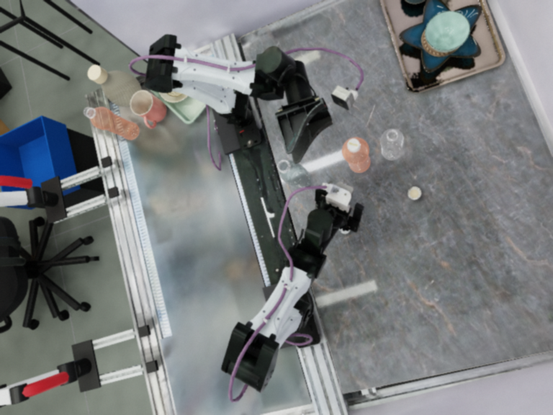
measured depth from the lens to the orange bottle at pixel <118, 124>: 126.3 cm
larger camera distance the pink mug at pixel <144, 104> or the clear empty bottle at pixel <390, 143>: the pink mug
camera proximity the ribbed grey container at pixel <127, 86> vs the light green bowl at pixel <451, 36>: the light green bowl
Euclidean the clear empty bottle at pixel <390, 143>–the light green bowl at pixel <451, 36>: 39.0 cm
